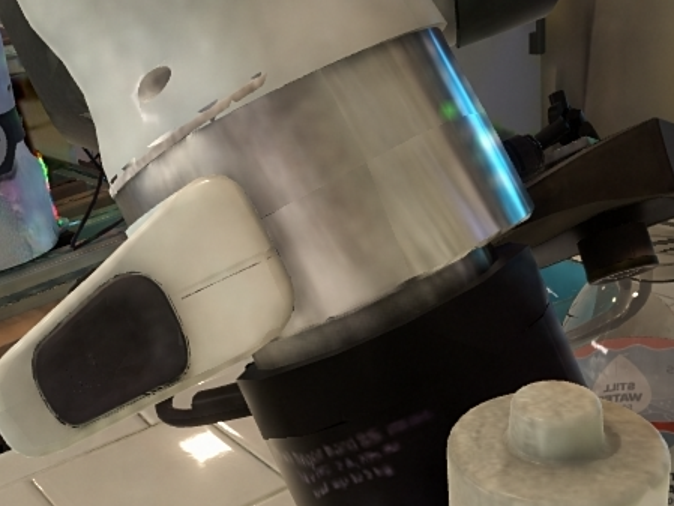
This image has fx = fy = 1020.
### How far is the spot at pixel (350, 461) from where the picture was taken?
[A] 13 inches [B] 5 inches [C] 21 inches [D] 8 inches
D

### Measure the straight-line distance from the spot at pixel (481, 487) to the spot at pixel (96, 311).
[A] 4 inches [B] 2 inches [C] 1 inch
A

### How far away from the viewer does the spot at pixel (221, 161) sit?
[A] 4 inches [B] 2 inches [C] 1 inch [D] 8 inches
D

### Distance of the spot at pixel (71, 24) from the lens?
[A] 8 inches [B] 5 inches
A

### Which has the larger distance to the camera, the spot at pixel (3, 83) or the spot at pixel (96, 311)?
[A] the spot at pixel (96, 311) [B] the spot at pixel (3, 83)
B

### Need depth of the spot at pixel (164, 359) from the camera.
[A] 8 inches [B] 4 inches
A

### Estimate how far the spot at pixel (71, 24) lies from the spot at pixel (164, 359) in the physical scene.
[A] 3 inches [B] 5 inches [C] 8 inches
A

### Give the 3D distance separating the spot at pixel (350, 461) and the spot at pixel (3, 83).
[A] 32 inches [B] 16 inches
A

